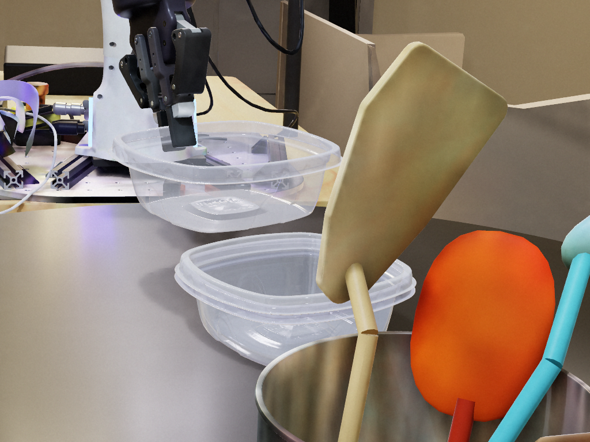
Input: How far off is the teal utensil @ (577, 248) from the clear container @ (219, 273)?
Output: around 0.501 meters
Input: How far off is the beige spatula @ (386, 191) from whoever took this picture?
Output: around 0.466 meters
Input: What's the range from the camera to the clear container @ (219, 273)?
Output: around 0.917 meters
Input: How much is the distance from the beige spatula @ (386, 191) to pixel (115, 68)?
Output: around 1.037 meters
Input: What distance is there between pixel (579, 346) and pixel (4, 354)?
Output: around 0.473 meters
